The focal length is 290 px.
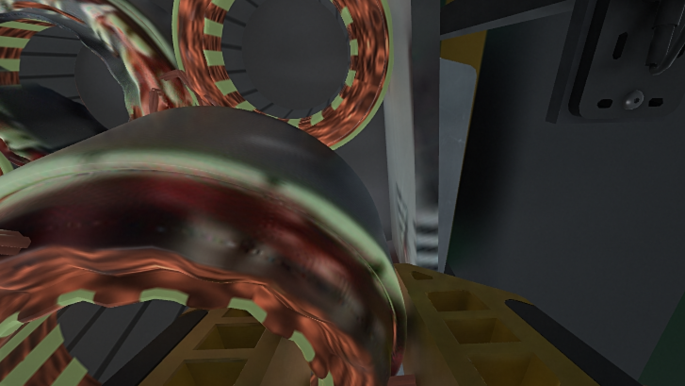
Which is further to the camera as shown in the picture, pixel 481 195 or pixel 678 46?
pixel 481 195

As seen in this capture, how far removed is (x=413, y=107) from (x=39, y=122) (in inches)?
8.00

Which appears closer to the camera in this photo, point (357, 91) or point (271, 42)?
point (357, 91)

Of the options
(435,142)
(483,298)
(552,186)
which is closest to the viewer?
(483,298)

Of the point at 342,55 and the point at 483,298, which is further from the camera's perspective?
the point at 342,55

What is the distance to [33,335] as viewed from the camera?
6.5 centimetres

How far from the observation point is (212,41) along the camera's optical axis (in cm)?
13.9

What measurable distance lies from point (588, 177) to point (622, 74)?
1076 millimetres

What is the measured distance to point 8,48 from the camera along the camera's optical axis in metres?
0.143

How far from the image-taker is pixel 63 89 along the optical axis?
0.594 ft

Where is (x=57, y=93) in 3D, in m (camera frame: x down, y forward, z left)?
(-0.060, 0.177, 0.173)

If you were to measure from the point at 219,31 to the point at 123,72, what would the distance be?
0.048 meters

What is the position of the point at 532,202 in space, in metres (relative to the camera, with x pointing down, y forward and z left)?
(0.034, 1.048, -0.693)

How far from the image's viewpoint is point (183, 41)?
134mm

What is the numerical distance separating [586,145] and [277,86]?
1159 millimetres

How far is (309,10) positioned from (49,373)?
200mm

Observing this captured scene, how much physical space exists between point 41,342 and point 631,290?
1.795 metres

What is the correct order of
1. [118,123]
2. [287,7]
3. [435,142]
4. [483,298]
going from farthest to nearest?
[118,123], [287,7], [435,142], [483,298]

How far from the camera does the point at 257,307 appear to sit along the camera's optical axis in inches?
2.16

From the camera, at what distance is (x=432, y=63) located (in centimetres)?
11.5

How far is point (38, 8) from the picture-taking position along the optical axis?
0.128 meters

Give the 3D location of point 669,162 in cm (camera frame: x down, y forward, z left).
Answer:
(-10.5, 99.6, -114.0)

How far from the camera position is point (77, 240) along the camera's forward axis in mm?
45
